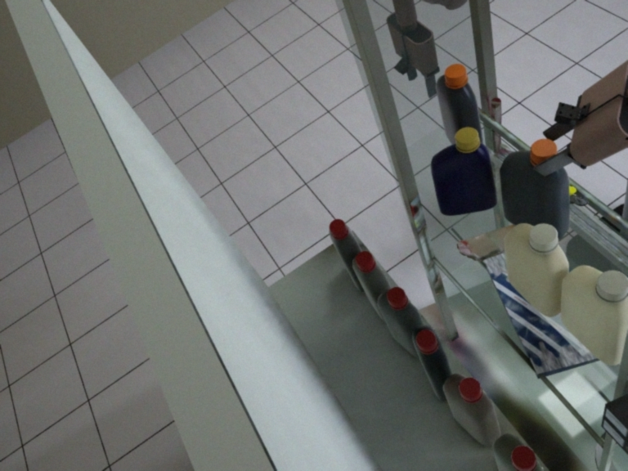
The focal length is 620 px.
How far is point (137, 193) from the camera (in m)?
0.599
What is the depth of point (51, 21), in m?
0.844
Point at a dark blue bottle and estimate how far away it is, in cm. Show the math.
Position in the image: (455, 183)
Endpoints: (433, 183), (493, 172)
Span in the image = √((493 - 433)² + (183 - 172)²) = 61 px
Real span ≈ 11.7 cm
Distance from the camera = focal length × real span / span in the image = 620 × 11.7 / 61 = 118.9 cm
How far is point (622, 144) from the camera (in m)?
0.877
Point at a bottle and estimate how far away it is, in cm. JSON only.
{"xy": [484, 420], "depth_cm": 119.5}
